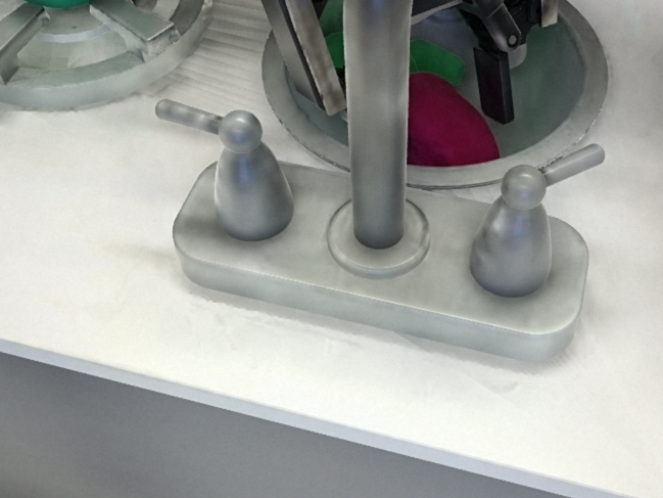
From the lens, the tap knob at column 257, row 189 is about 31.0 cm away.
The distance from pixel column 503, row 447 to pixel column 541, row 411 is 2.0 cm.
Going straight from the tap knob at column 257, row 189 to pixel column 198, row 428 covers 11.2 cm.
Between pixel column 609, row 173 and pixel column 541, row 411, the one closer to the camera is pixel column 541, row 411.
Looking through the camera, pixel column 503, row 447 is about 28.9 cm away.
